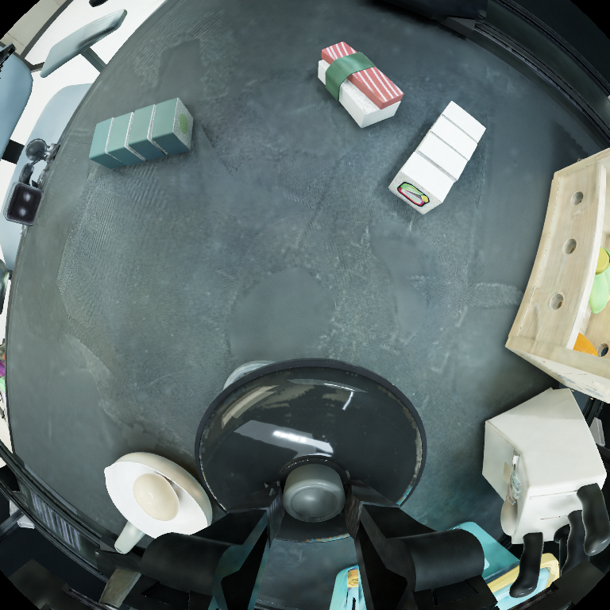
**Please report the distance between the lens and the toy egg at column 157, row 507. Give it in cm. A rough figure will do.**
18 cm

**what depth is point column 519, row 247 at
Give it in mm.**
200 mm

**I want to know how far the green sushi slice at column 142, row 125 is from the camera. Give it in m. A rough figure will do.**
0.16 m

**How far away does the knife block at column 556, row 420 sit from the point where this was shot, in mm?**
154 mm

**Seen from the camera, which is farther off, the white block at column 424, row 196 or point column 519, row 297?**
point column 519, row 297

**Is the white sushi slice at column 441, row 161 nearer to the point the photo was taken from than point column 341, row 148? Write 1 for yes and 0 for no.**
1

